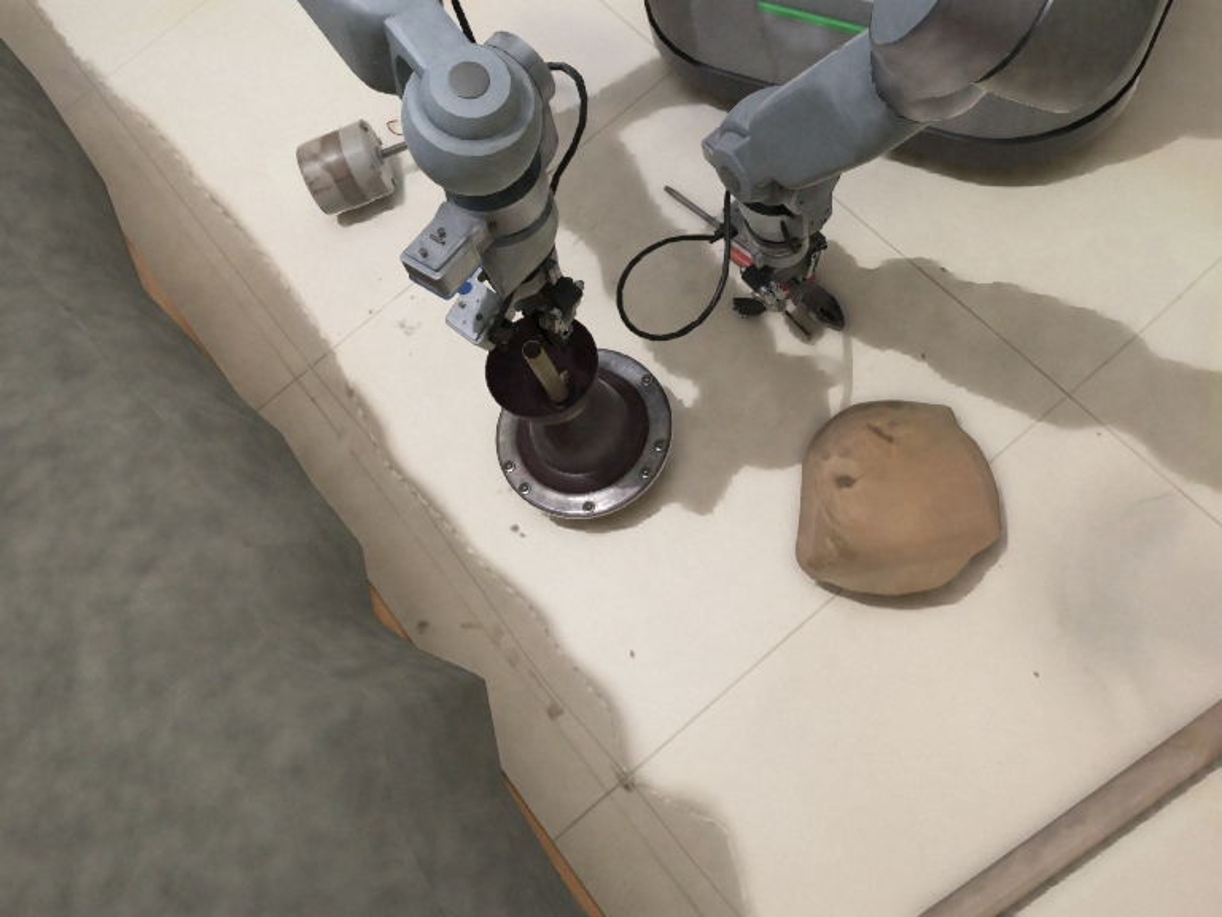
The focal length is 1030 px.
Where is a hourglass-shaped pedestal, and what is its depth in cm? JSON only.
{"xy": [637, 378], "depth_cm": 113.3}
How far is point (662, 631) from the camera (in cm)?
108.4
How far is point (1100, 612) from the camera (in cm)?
100.4
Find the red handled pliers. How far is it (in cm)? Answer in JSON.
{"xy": [820, 300], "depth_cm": 116.4}
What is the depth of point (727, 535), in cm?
110.5
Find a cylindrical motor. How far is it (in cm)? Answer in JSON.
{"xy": [361, 172], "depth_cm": 127.6}
